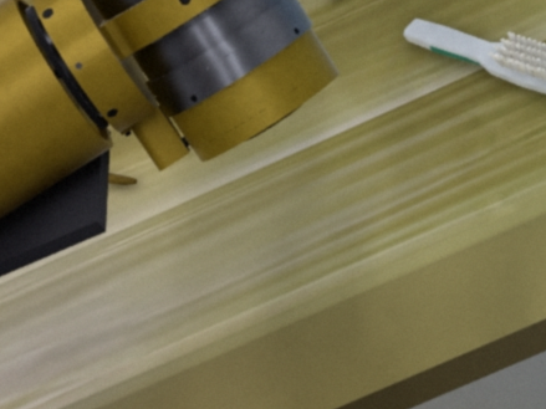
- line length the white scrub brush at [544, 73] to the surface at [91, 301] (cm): 37
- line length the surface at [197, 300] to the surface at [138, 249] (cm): 9
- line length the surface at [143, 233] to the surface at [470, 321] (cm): 34
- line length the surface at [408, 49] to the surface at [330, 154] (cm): 10
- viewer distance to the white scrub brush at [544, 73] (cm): 315
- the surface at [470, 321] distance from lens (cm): 306
